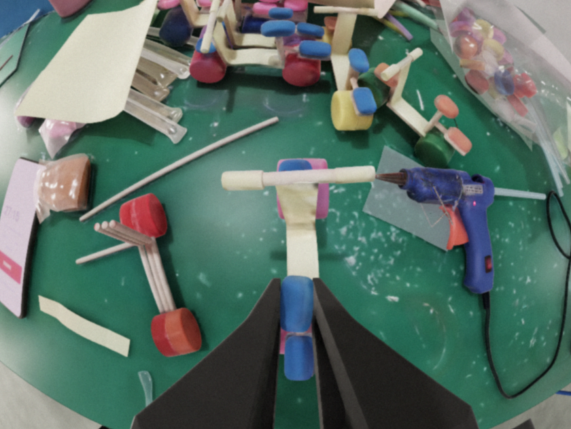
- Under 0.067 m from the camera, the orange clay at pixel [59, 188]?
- No.
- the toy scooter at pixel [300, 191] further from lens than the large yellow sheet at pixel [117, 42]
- No.
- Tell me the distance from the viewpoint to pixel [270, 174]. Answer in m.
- 0.089 m.
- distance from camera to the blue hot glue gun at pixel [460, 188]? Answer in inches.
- 7.1 in.
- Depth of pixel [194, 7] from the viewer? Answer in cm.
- 18.1 cm.
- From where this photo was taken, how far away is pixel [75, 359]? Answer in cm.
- 16.2 cm.
